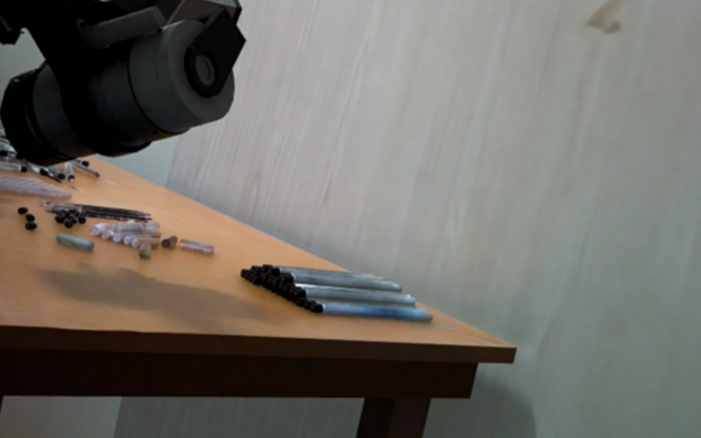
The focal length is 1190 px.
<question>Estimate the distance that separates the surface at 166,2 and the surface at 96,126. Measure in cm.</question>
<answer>approximately 16.6 cm</answer>
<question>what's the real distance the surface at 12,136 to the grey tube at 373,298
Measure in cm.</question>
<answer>approximately 53.4 cm</answer>
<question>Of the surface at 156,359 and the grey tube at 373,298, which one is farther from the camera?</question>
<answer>the grey tube at 373,298</answer>
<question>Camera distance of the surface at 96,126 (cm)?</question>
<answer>approximately 68.5 cm</answer>
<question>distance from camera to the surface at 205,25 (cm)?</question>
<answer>approximately 68.7 cm</answer>
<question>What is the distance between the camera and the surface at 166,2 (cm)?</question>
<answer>approximately 81.9 cm</answer>
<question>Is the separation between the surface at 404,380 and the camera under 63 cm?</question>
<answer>no</answer>
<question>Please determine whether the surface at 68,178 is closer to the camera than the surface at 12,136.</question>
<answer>no</answer>
